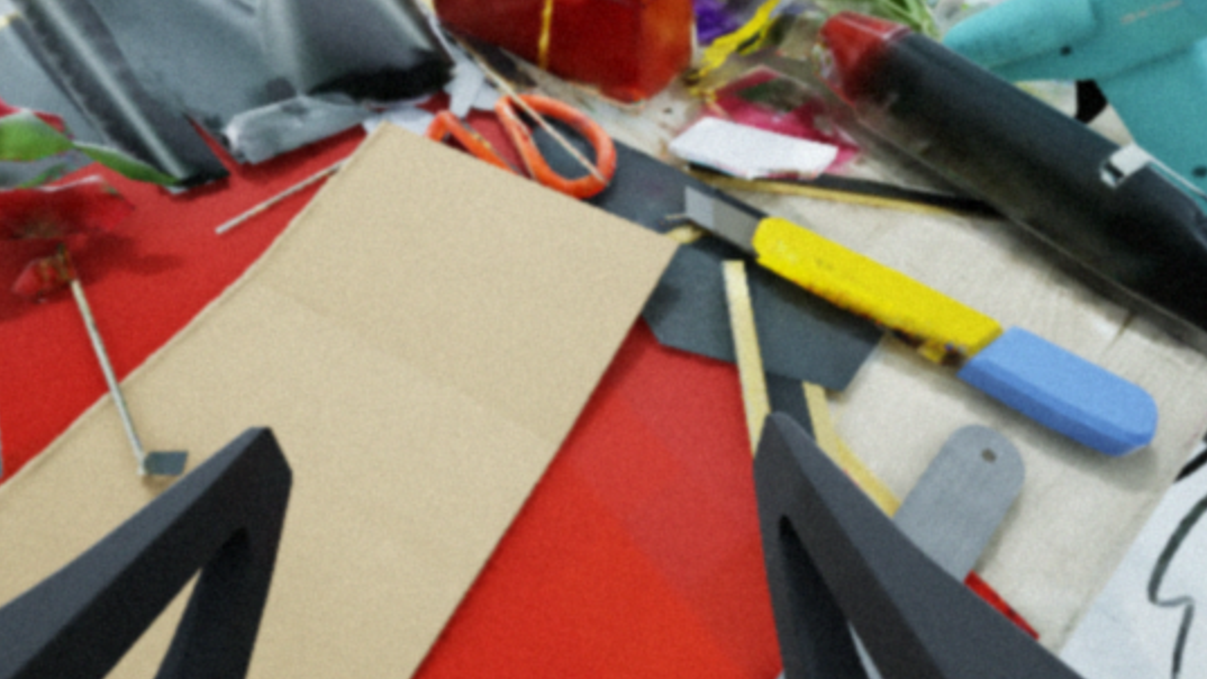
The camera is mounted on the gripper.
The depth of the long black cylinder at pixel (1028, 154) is 286 mm.
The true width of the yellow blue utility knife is 26 mm.
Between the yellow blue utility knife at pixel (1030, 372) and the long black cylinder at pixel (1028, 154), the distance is 106 mm.
